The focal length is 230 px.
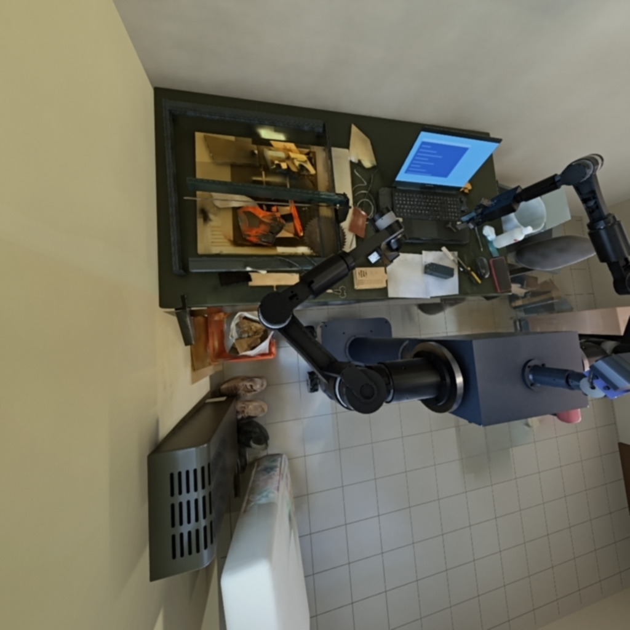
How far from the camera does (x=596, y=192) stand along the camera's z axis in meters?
0.67

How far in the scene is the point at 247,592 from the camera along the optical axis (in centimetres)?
76.5

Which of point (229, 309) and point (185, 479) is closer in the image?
point (185, 479)

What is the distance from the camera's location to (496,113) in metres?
1.13

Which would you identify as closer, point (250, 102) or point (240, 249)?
point (240, 249)

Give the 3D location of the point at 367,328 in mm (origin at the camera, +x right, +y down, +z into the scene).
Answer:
(340, 89, 1500)

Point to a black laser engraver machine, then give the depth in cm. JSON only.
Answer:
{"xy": [189, 107], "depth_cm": 84.2}

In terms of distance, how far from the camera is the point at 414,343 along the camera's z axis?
2.231 ft

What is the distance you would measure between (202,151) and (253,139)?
0.672ft

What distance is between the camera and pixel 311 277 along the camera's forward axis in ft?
1.73

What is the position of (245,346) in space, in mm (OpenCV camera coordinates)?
(-386, 173, 1295)

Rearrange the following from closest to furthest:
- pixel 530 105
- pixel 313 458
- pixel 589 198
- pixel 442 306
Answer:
pixel 589 198
pixel 530 105
pixel 313 458
pixel 442 306

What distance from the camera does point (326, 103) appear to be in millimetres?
1021

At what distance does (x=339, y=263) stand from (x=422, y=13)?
0.92m

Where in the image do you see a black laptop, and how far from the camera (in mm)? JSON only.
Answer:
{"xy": [427, 165], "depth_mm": 962}

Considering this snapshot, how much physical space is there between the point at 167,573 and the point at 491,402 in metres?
1.03

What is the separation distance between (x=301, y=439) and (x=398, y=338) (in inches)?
43.01

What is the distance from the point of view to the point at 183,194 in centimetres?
87.6

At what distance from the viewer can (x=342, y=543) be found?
1.62m
